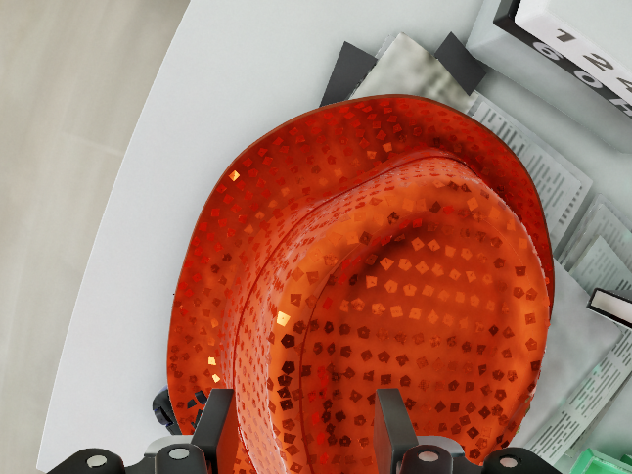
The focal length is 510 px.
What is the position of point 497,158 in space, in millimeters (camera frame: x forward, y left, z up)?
(262, -97, 43)

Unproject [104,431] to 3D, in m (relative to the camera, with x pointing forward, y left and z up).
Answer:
(0.294, 0.137, -0.124)

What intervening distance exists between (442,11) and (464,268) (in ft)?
0.541

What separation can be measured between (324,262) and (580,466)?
0.282 meters

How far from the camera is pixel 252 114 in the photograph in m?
0.273

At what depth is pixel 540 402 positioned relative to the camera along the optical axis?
30.2cm

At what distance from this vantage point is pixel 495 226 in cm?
19.6

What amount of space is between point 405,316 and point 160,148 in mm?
163

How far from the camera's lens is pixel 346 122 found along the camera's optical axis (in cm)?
25.0

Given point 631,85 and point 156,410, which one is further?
point 156,410

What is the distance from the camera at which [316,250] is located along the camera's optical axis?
182 millimetres

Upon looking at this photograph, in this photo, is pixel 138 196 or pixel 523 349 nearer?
pixel 523 349

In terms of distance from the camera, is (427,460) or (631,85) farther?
(631,85)

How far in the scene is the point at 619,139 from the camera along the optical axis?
0.280 meters

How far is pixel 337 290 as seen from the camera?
189 millimetres

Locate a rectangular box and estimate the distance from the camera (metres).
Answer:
(522,18), 0.180 metres

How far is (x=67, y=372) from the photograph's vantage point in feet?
0.933

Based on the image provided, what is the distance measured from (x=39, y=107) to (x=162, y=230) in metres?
0.704
